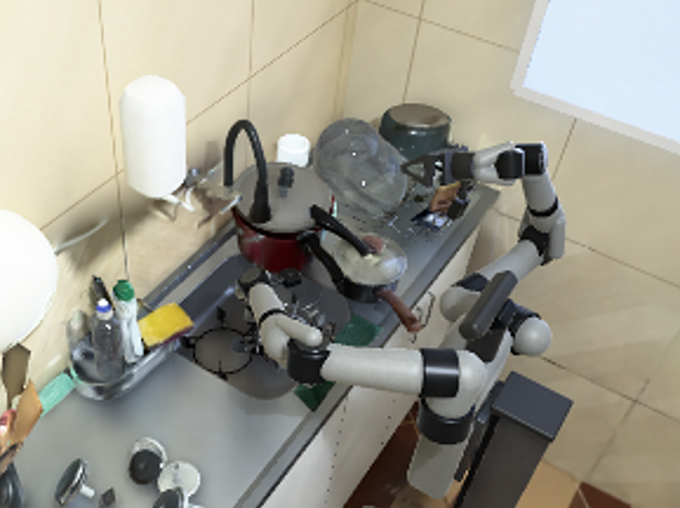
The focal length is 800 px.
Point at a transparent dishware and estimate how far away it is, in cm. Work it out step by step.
Pixel: (358, 161)
Edge pixels: (313, 154), (388, 154)
Size in the image = 388 - 313 = 75 px
Actual size ≈ 18.7 cm
Depth = focal length * actual size / size in the image = 800 * 18.7 / 75 = 199.5 cm
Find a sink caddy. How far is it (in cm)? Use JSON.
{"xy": [83, 379], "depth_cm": 171.6}
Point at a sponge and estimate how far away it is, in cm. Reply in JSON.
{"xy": [168, 328], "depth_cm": 179.2}
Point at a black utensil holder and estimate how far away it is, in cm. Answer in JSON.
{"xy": [10, 499], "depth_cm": 150.8}
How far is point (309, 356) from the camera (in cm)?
138.7
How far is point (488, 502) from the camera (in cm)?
169.3
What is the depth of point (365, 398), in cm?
212.4
